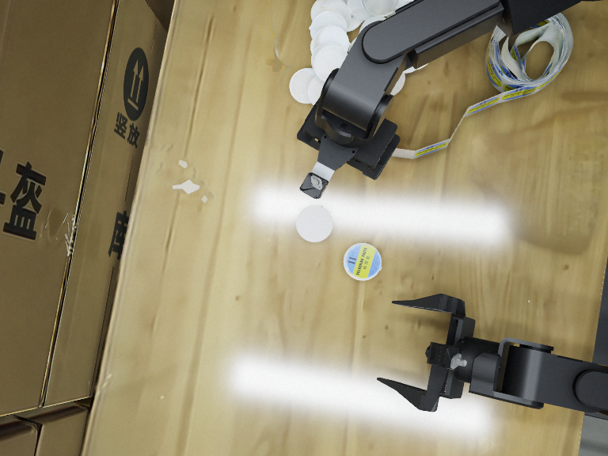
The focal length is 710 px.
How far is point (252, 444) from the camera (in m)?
1.035
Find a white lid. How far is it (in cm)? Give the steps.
Pixel: (334, 4)
Edges: (319, 5), (351, 18)
Apparent size = √((351 − 319)² + (18 − 5)²) = 35 px
Real size ≈ 5.1 cm
Depth = focal length × real size ÷ apparent size = 710 × 5.1 ÷ 35 = 103.5 cm
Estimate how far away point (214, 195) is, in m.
1.093
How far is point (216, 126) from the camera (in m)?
1.106
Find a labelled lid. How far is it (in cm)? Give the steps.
Pixel: (366, 260)
Edges: (343, 261), (381, 261)
Apparent size = 381 − 343 = 38 px
Real size ≈ 5.4 cm
Depth = focal length × real size ÷ apparent size = 710 × 5.4 ÷ 38 = 100.9 cm
